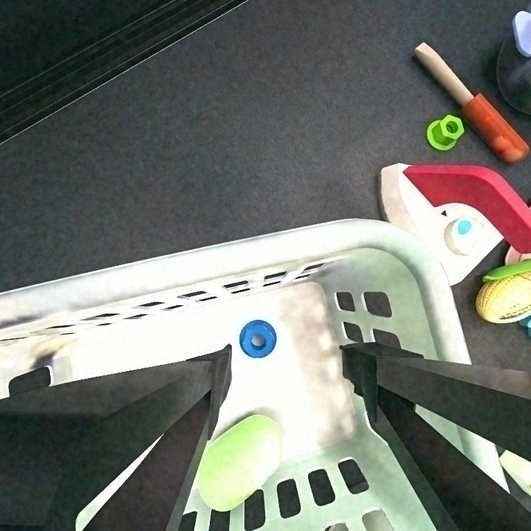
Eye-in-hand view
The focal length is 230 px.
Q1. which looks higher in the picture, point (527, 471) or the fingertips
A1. The fingertips are higher in the picture.

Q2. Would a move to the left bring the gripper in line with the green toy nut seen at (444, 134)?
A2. no

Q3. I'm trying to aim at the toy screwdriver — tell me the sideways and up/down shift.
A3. 19.5 centimeters to the right and 18.9 centimeters up, roughly.

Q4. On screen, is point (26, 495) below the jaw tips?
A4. Yes.

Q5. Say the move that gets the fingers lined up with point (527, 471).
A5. Approximately 21.4 centimeters to the right and 14.3 centimeters down.

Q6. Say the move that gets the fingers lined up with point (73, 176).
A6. Needs 18.6 centimeters to the left and 11.3 centimeters up to point at point (73, 176).

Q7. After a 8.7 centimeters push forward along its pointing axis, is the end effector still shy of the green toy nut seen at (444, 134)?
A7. yes

